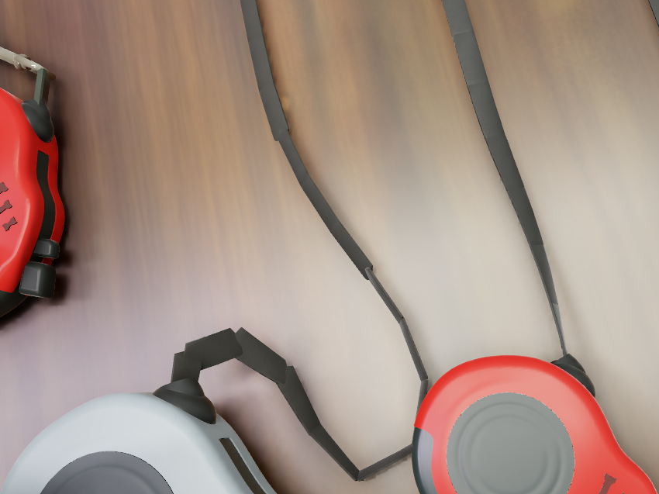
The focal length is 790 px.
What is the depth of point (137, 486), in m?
0.265
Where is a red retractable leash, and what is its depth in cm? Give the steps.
Location: (502, 490)
Edges: (413, 473), (645, 473)
Size in pixels = 645 - 413 = 232 px
Physical size ~ 8.3 cm
Distance from the camera = focal length * physical size / size in pixels = 790 * 8.3 / 232 = 28.3 cm
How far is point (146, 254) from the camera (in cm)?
36.6
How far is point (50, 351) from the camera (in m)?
0.362
